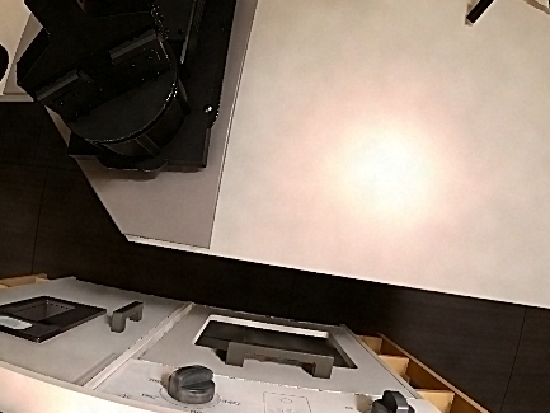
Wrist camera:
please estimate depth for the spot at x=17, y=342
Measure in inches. Approximately 11.9 in.
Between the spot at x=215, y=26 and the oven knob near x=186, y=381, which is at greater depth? The spot at x=215, y=26.
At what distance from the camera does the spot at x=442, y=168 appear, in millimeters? Approximately 378 mm.
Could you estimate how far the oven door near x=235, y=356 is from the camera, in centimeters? Approximately 39.5 cm.
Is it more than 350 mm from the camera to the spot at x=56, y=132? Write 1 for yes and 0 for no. 1
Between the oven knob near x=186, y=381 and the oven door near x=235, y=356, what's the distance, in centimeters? Approximately 12.1 cm.
